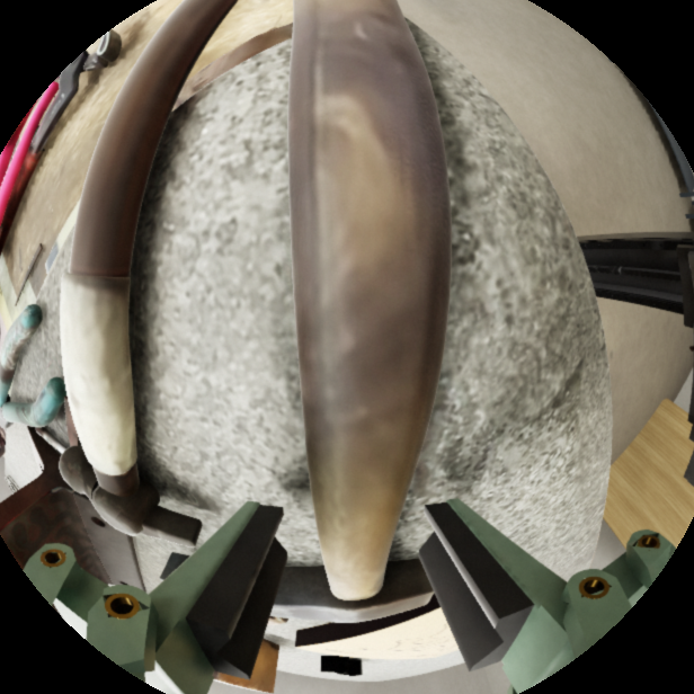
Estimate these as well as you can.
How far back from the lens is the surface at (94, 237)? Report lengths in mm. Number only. 44
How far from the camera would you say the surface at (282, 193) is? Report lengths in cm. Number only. 6.1
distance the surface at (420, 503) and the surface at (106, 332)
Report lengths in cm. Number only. 11.8
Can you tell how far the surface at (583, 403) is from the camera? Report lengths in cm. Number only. 8.0
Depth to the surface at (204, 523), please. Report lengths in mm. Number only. 92
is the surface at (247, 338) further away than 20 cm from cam Nope.
